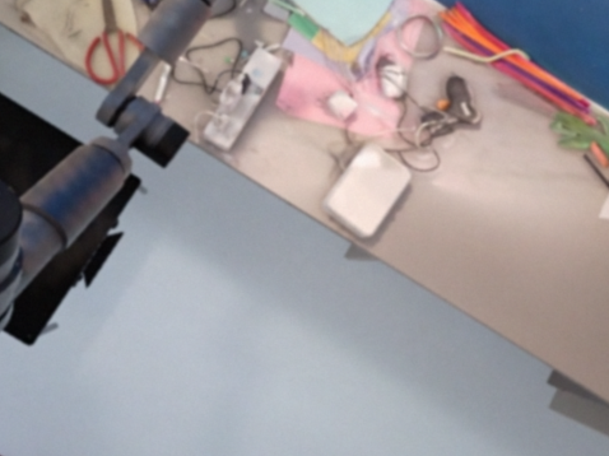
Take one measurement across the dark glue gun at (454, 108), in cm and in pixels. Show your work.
True span ≈ 8.9 cm
Opposite edges: (438, 100), (480, 121)
Span in pixels = √((480 - 438)² + (121 - 100)²) = 47 px
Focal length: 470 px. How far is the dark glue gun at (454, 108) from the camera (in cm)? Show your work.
Distance = focal length × true span / span in pixels = 470 × 8.9 / 47 = 89.0 cm
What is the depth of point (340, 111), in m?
0.871
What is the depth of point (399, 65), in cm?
92.4
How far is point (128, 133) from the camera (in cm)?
58.1
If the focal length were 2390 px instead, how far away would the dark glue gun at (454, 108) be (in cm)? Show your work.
Distance = focal length × true span / span in pixels = 2390 × 8.9 / 47 = 452.6 cm
